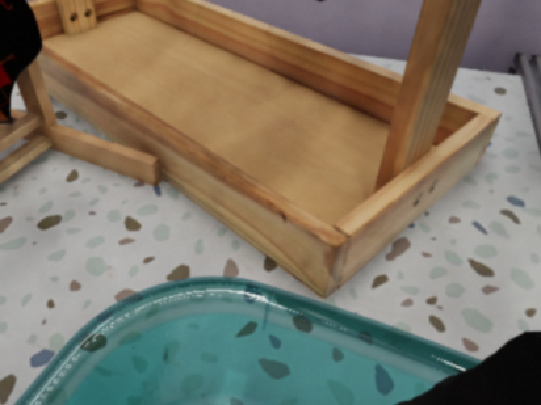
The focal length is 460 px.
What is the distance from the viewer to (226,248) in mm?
361

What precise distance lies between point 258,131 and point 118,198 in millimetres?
159

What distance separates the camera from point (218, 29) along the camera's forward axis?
1.985 feet

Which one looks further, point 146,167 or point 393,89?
point 393,89

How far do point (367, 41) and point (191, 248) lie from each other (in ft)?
1.512

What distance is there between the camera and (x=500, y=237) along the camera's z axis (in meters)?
0.386

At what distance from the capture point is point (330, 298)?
331 mm

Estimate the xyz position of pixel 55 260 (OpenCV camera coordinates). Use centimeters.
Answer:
(-16.6, 4.5, 34.2)

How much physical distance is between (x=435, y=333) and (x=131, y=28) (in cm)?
58.2

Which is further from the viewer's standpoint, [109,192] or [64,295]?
[109,192]

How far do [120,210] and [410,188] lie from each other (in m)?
0.235

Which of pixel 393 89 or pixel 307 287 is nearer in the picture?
pixel 307 287

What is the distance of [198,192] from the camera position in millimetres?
383

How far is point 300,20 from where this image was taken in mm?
681

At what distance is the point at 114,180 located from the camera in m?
0.417

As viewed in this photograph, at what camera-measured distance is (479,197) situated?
42.3 cm

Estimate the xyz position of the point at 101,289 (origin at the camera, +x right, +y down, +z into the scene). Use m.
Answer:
(-0.123, 0.063, 0.325)

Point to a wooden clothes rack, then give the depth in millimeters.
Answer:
(175, 84), 544 millimeters
